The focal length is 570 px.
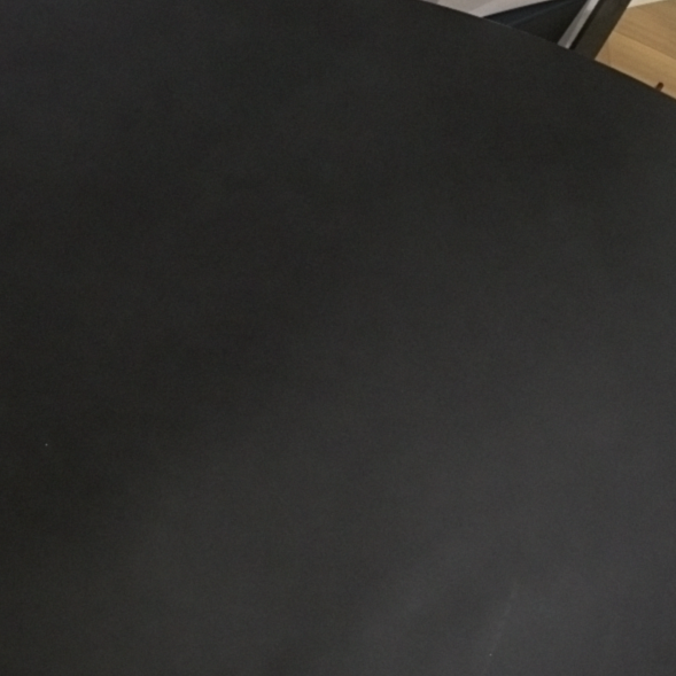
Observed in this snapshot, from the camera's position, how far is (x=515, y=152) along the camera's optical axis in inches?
10.19

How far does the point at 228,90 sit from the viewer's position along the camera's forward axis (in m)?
0.257

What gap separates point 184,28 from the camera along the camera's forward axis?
0.881 ft

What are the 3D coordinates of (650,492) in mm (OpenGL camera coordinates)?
(138, -62, -218)

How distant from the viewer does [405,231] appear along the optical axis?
9.48 inches

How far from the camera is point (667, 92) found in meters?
1.299

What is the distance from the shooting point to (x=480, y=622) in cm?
19.8

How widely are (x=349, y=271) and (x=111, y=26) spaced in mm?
196

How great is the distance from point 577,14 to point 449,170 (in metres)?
0.679

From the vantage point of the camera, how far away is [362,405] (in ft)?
0.715

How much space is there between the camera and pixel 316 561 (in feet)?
0.656

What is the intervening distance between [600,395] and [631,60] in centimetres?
152.4

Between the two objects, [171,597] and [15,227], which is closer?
[171,597]

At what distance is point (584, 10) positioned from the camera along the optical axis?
0.689m

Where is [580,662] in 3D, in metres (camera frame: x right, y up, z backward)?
(0.104, -0.130, -0.195)

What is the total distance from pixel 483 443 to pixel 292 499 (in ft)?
0.257

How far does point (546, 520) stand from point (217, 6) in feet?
0.988

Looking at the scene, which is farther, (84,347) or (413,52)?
(413,52)

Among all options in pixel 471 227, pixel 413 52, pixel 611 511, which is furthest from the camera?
pixel 413 52

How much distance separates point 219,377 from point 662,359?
0.646 ft

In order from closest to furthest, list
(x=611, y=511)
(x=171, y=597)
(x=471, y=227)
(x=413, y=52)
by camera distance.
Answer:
(x=171, y=597)
(x=611, y=511)
(x=471, y=227)
(x=413, y=52)

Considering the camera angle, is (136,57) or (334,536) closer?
(334,536)

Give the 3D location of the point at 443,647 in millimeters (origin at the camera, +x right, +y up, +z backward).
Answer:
(43, -117, -194)
